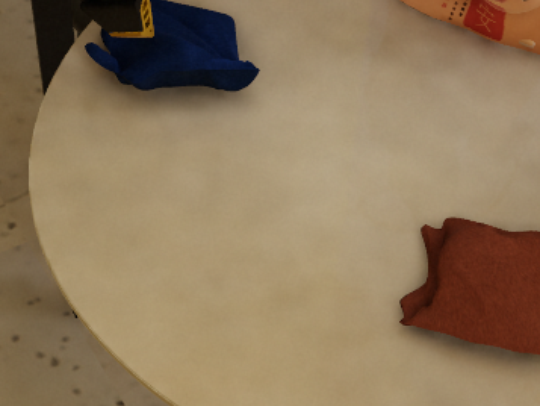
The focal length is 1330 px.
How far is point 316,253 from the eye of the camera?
1.214m

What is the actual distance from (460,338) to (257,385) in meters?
0.177

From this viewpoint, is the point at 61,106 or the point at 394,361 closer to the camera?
the point at 394,361

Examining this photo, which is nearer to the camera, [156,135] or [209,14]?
[156,135]

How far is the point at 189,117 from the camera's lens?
1314 mm

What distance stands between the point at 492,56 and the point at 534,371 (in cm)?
38.8

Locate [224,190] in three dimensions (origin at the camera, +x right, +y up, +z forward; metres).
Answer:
(-0.041, 0.012, 1.257)

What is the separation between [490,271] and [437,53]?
0.319 m

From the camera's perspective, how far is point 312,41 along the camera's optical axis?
4.555 ft

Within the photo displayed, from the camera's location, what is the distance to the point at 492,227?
1.229 m

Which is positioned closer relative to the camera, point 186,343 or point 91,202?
point 186,343

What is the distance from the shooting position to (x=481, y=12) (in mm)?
1386

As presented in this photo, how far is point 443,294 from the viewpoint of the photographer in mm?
1154

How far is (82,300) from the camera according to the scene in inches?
46.19

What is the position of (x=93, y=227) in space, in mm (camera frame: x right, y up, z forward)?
(-156, -22, 1224)

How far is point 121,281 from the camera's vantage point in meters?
1.188

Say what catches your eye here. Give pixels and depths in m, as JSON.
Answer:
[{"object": "blue cloth", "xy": [179, 29], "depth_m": 1.347}, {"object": "brown cloth", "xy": [537, 277], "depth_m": 1.164}]

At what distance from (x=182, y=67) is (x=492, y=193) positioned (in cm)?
31.8
